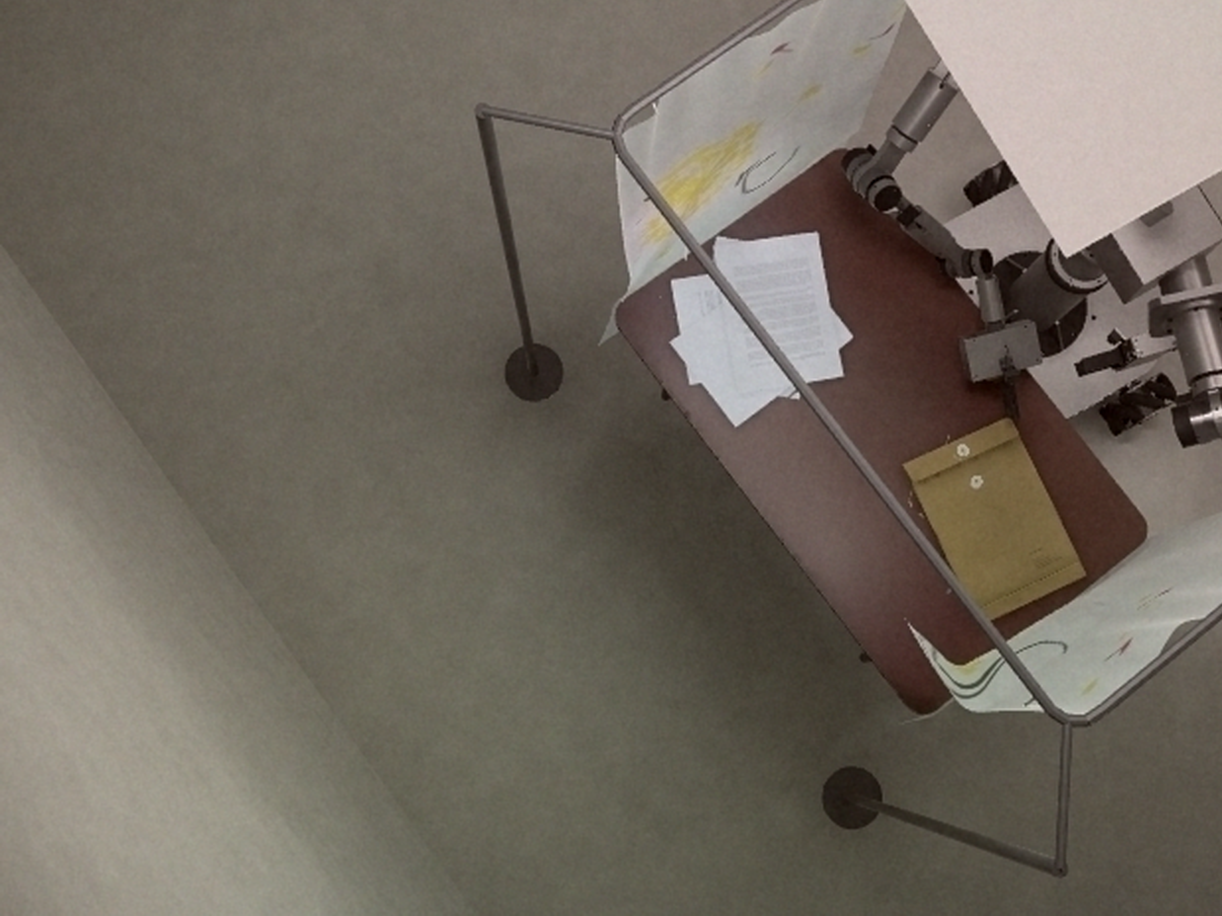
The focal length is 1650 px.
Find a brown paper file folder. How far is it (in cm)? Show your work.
Pixel: (984, 504)
Opposite edges: (953, 440), (1031, 601)
Size in the image = √((1031 − 953)² + (601 − 440)²) = 179 px
Actual size ≈ 34.2 cm
Depth = focal length × actual size ÷ size in the image = 1650 × 34.2 ÷ 179 = 315.3 cm
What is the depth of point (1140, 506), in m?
4.003
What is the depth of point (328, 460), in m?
3.847
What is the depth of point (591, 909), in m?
3.689
